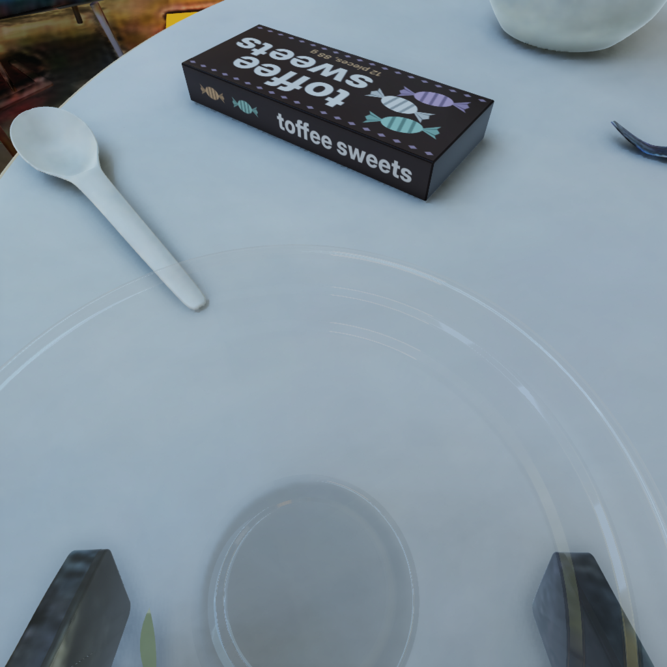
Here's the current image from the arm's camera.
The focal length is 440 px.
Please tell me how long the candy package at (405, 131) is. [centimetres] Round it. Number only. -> 16
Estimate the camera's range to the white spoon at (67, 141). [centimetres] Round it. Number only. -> 22
